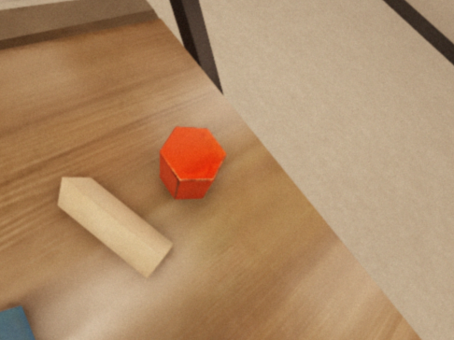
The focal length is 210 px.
The distance between the camera and the plain wooden triangular prism comes out to 0.13 meters.
The red hexagonal block at x=182, y=173 has a width of 0.04 meters.
The depth of the red hexagonal block at x=182, y=173 is 0.12 meters.
